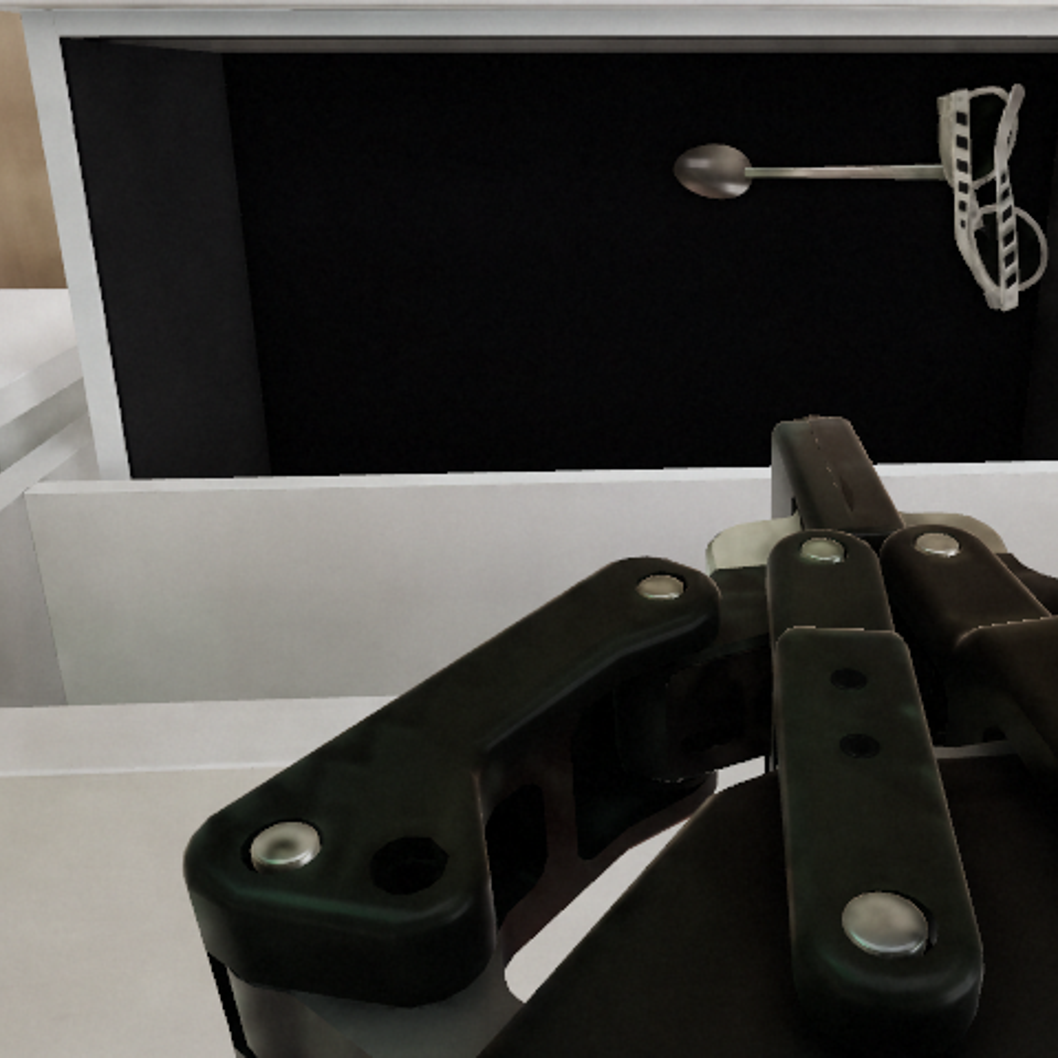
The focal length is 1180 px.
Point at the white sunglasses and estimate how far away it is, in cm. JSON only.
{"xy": [990, 256], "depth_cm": 67.2}
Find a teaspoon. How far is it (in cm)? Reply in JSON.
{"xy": [717, 177], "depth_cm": 65.6}
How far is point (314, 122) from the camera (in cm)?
64.5
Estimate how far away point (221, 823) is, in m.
0.091
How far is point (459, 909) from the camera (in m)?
0.084
